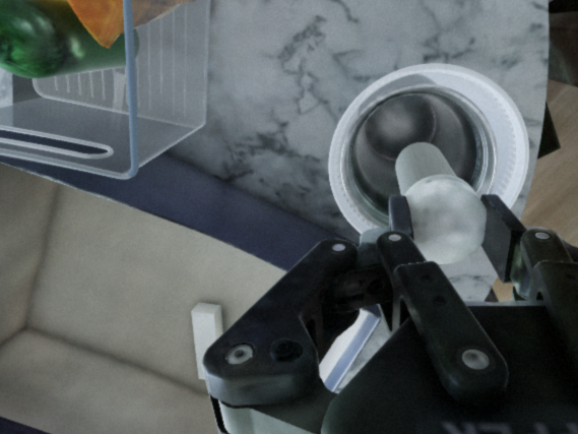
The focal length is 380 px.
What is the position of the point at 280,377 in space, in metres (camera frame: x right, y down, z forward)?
(-0.001, 0.032, 0.078)

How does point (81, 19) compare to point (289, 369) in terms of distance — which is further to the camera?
point (81, 19)

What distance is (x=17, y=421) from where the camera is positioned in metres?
0.420

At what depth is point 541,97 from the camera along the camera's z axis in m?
0.299

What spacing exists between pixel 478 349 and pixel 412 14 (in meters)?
0.302

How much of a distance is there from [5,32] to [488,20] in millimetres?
320

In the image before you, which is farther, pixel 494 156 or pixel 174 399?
pixel 174 399

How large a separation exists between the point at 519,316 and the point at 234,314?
39.0 centimetres

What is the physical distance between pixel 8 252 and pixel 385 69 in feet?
1.232

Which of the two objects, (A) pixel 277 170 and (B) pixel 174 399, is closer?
(A) pixel 277 170

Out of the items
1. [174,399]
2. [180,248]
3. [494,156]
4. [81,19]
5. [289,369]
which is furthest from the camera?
[174,399]

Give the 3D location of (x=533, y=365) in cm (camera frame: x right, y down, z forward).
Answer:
(5.1, 3.1, 7.1)

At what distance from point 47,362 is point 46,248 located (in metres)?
0.128

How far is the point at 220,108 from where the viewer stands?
35.7 centimetres

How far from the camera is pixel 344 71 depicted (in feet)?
1.060

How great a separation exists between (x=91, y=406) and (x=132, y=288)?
0.125 m

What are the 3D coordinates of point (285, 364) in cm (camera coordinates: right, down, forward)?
(0.0, 3.0, 8.0)

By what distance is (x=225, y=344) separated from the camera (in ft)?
0.286

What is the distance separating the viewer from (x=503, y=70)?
29.6cm

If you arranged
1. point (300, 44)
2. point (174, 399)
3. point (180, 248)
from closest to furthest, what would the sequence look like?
point (300, 44)
point (180, 248)
point (174, 399)

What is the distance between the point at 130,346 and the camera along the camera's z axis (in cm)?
49.6

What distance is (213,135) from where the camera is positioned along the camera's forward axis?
370 millimetres

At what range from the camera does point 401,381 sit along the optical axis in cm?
7.3
